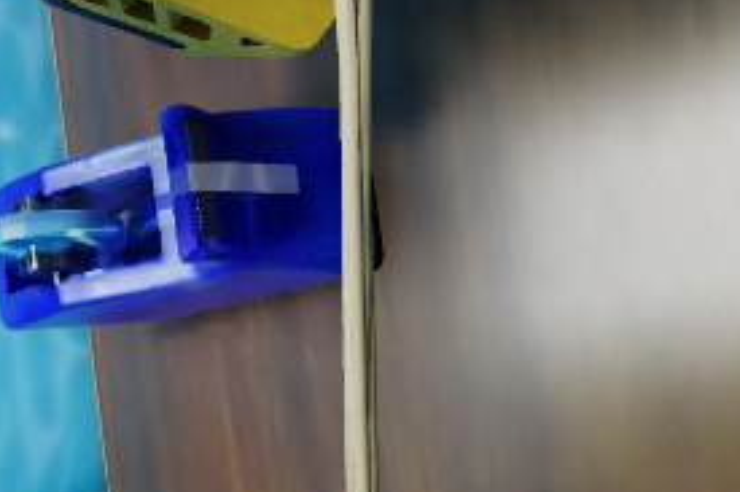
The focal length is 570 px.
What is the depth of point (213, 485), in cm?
26.2
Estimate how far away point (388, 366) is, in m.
0.19
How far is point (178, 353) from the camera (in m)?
0.27
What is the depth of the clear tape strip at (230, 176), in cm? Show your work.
True span ≈ 2.9 cm
Edges: (188, 175), (298, 179)
Span in the image = √((298 - 188)² + (179 - 175)²) = 110 px
Depth = focal length · true span / span in the image = 570 · 2.9 / 110 = 15.0 cm
